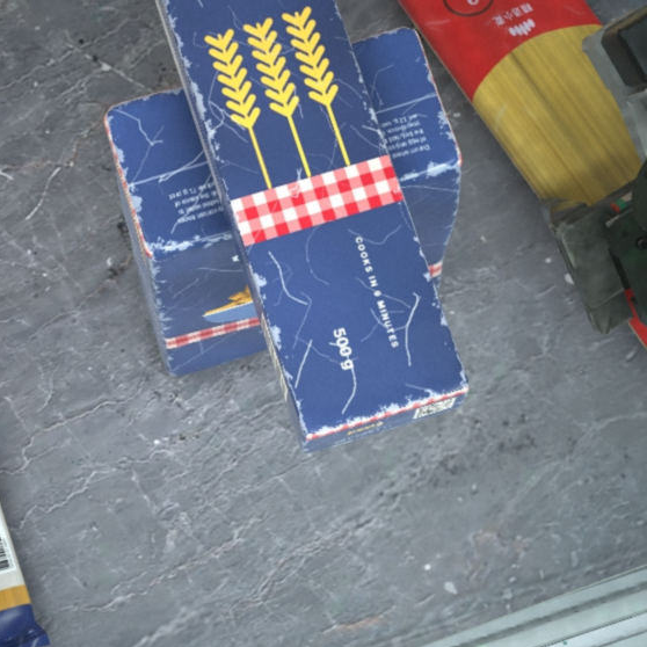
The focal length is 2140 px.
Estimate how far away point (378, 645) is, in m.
1.033
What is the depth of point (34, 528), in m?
1.054
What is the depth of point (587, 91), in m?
1.083
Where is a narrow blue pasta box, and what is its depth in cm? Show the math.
Pixel: (385, 339)
Endpoints: (229, 229), (396, 175)
Size in pixels = sqrt((396 - 229)^2 + (229 - 175)^2) = 176 px
True size: about 7.0 cm
Distance = focal length * true size / size in pixels = 2140 * 7.0 / 176 = 85.1 cm
